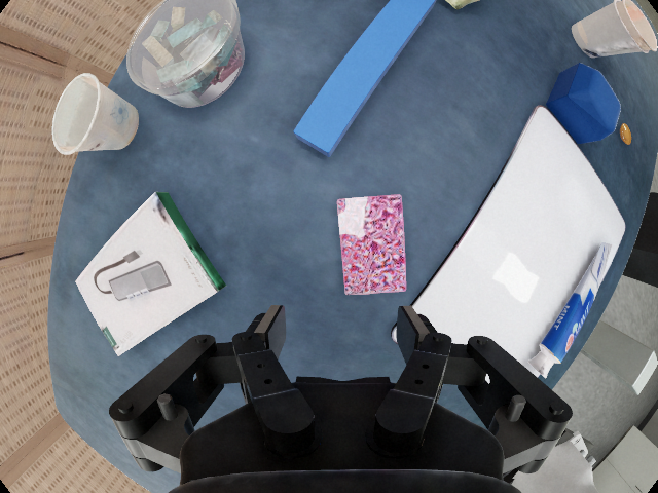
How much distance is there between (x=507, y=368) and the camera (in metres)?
0.08

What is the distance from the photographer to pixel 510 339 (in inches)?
9.65

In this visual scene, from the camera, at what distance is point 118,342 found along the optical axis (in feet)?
0.80

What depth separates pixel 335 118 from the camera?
201mm

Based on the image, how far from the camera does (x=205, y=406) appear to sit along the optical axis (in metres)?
0.09

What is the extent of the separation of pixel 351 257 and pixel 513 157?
0.606ft

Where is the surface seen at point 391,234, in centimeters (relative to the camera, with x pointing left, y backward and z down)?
(-5.3, -23.5, -1.0)

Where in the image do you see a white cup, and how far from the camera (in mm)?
(93, 111), 190 mm

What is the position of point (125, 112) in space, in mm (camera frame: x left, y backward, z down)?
(193, -192, -127)

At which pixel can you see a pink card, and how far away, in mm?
(384, 269), 241 mm

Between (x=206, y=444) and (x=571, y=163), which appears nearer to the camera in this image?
(x=206, y=444)

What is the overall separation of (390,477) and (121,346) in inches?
13.57

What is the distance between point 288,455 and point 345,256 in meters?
0.19

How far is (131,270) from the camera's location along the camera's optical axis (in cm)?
22.9

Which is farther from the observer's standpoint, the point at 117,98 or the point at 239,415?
the point at 117,98

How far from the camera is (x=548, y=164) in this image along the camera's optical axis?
0.702ft

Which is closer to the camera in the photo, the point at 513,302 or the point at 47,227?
the point at 513,302

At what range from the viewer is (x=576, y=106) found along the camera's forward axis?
0.17 m

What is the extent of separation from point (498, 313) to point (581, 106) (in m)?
0.23

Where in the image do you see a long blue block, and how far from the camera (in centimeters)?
(317, 131), 20.3 centimeters
